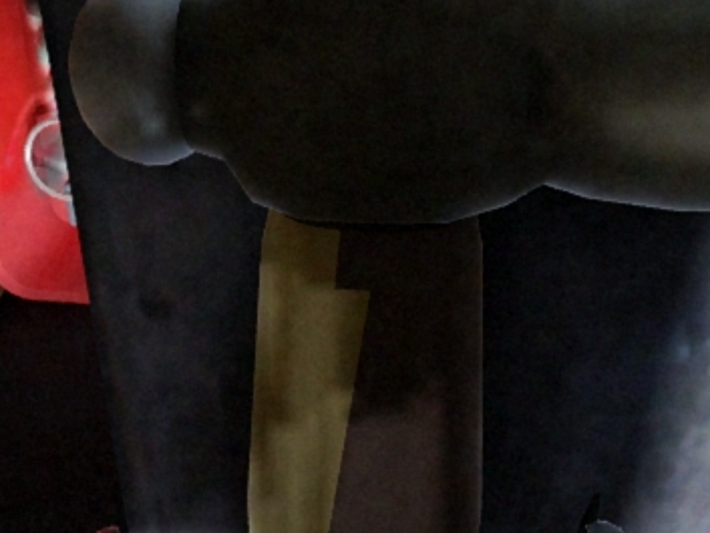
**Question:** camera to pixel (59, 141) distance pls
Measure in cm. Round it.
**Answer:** approx. 26 cm

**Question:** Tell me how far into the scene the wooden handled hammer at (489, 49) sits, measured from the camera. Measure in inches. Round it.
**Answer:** approx. 2 in

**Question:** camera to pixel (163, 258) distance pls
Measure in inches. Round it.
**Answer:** approx. 3 in

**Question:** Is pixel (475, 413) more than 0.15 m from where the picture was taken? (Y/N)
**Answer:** N

